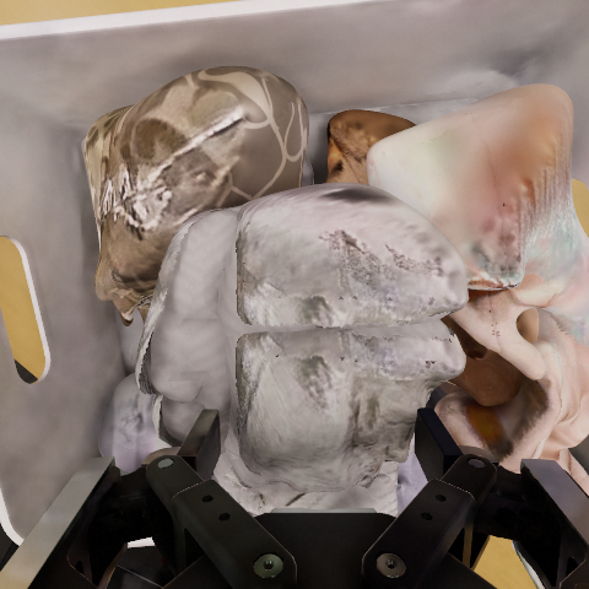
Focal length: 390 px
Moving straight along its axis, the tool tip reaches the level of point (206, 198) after 2.4 inches.
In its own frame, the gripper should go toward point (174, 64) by 3.2 inches left and 7.2 inches up.
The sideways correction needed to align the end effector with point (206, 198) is 2.4 inches left.
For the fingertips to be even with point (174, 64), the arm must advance 3.0 inches.
